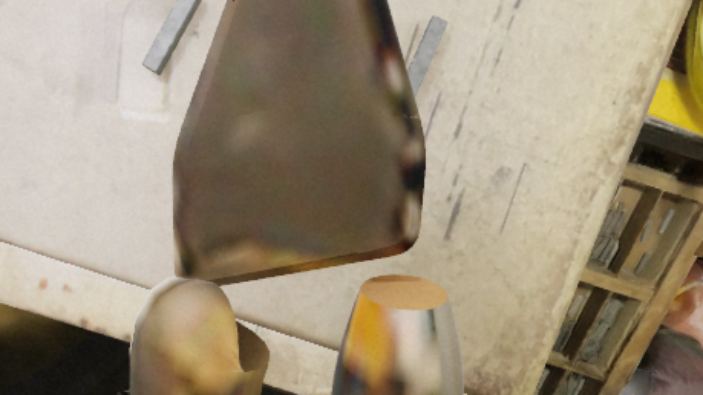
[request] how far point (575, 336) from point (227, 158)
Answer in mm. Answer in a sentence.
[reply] They're about 531 millimeters apart.
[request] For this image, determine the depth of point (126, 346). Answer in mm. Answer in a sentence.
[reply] That's 714 millimeters.
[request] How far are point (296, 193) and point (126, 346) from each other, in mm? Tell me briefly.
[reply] Approximately 753 millimeters.
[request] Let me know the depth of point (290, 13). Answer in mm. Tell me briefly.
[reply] 69 millimeters from the camera.
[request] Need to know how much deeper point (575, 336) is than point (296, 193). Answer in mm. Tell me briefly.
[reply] Roughly 451 millimeters.
